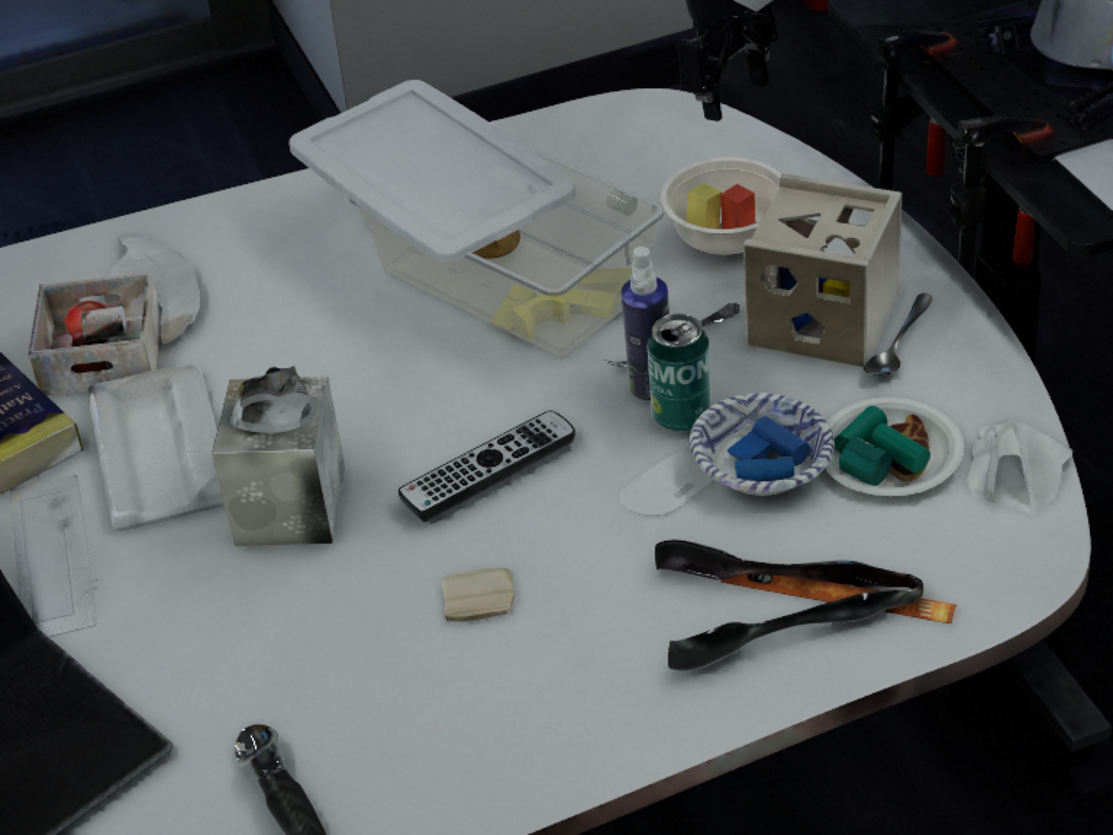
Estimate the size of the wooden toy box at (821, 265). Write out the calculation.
Physical size ≈ 19.8 cm
Endpoints: (806, 356), (836, 181)
Size in the image = √((836 − 806)² + (356 − 181)²) = 178 px
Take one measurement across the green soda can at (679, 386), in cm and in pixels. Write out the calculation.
Physical size ≈ 12.9 cm
Endpoints: (677, 313), (681, 431)
Size in the image = √((681 − 677)² + (431 − 313)²) = 118 px
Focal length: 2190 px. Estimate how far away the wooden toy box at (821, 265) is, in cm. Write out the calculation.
Distance from the camera = focal length × physical size / size in the image = 2190 × 19.8 / 178 = 243.6 cm
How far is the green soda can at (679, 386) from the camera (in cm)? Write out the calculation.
Distance from the camera = focal length × physical size / size in the image = 2190 × 12.9 / 118 = 239.4 cm
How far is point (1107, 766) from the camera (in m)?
2.926
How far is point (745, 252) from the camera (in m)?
2.387
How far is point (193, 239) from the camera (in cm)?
271.5
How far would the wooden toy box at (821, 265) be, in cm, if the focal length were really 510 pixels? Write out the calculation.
Distance from the camera = focal length × physical size / size in the image = 510 × 19.8 / 178 = 56.7 cm
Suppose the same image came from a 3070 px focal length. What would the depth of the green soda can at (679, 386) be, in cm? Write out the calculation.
Distance from the camera = focal length × physical size / size in the image = 3070 × 12.9 / 118 = 335.6 cm
